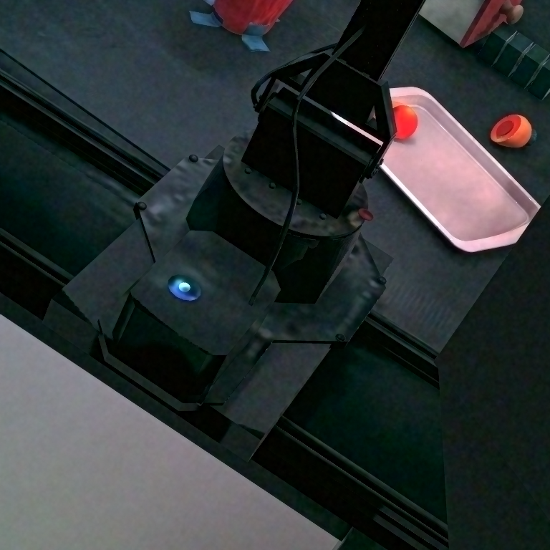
Checking: how far is the green block at (538, 61) from my camera right now?
A. 20 centimeters
B. 152 centimeters
C. 78 centimeters
D. 39 centimeters
B. 152 centimeters
How far is point (41, 61) from the green block at (538, 61)?
A. 59 centimeters
B. 233 centimeters
C. 463 centimeters
D. 117 centimeters
A. 59 centimeters
Based on this photo, what's the distance between point (280, 99) and point (508, 182)?
A. 43 centimeters
B. 92 centimeters
C. 413 centimeters
D. 194 centimeters
A. 43 centimeters
For this image, is point (508, 182) less than 300 centimeters away from the camera?
A. Yes
B. No
A. Yes
Which one is closer up, point (162, 138) or point (319, 93)?
A. point (319, 93)
B. point (162, 138)
A. point (319, 93)
Relative to the camera, is point (463, 157) farther off than point (280, 99)?
A. Yes
B. No
A. Yes
please estimate depth for point (350, 26)
A. 32 centimeters
B. 67 centimeters
C. 46 centimeters
D. 99 centimeters
D. 99 centimeters
Work out how far point (41, 61) is from the camera's viewpoint.
A. 211 centimeters
B. 124 centimeters
B. 124 centimeters
